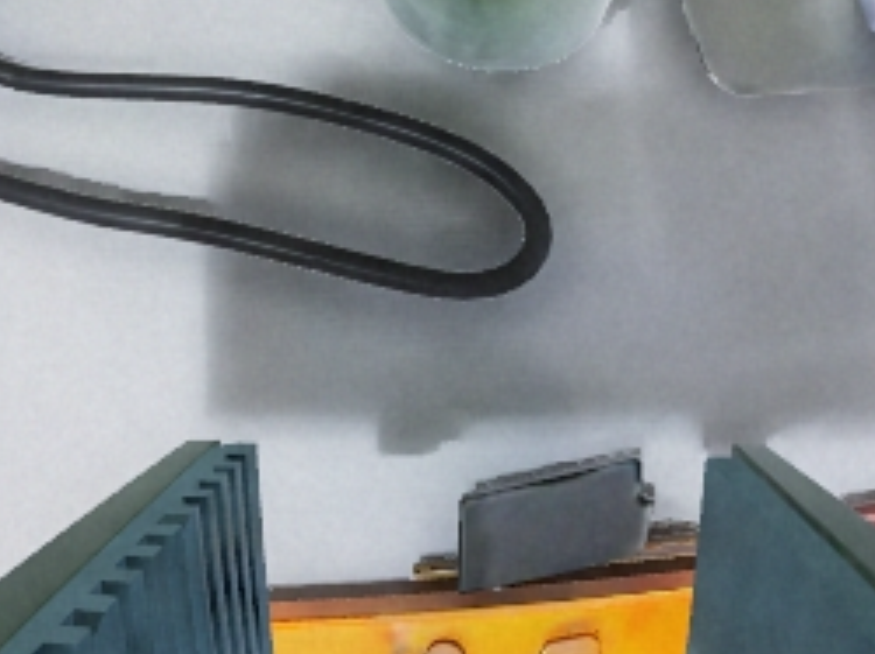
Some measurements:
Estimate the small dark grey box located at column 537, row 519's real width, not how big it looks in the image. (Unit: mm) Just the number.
16
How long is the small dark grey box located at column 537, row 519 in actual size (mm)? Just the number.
31
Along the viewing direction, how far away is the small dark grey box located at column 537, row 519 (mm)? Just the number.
129
